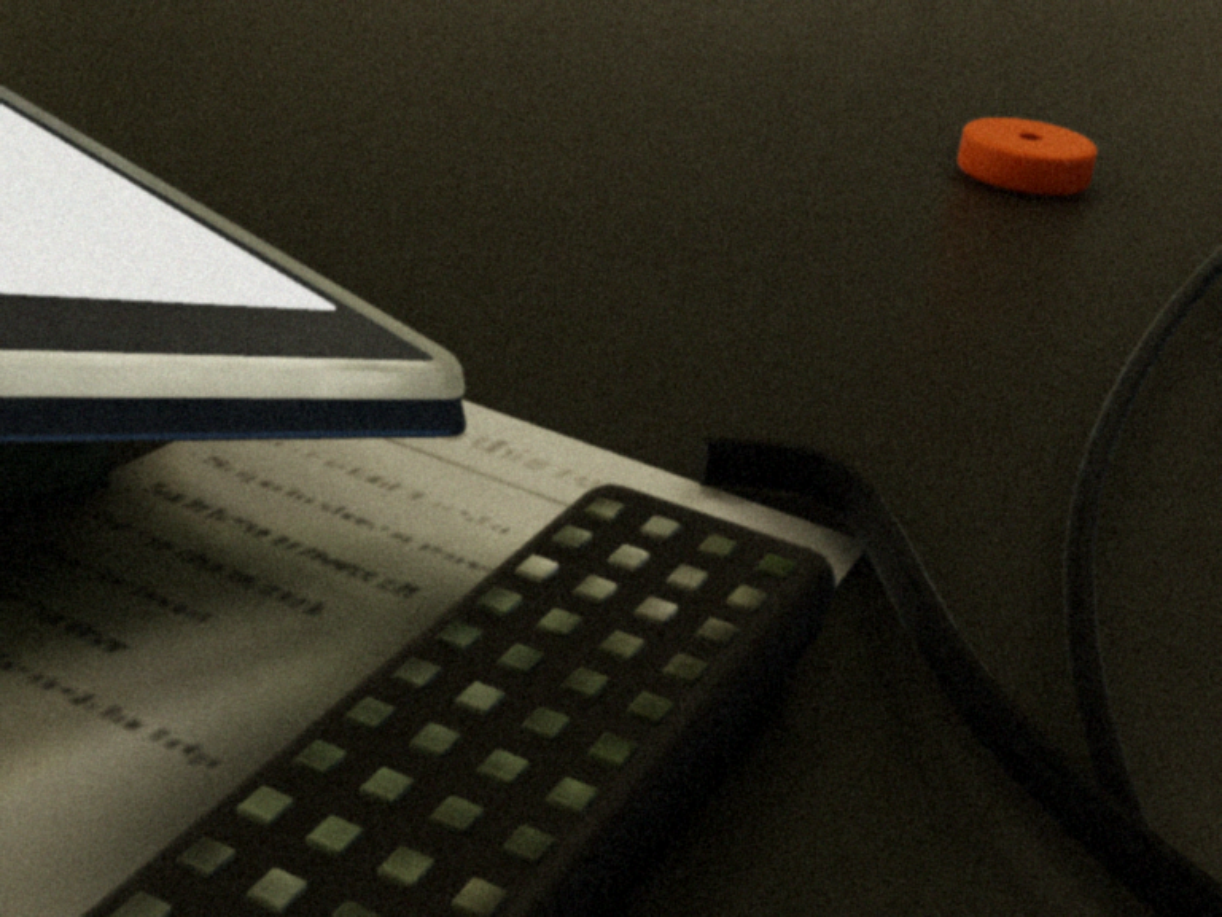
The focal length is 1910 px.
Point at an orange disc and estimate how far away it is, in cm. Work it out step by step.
Position in the image: (1039, 171)
Opposite edges: (961, 143), (1092, 169)
Size in pixels = √((1092 − 961)² + (169 − 143)²) = 134 px
Actual size ≈ 3.6 cm
Depth = focal length × actual size ÷ size in pixels = 1910 × 3.6 ÷ 134 = 51.3 cm
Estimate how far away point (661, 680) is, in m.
0.242
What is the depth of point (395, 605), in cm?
28.3
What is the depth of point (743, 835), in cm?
24.5
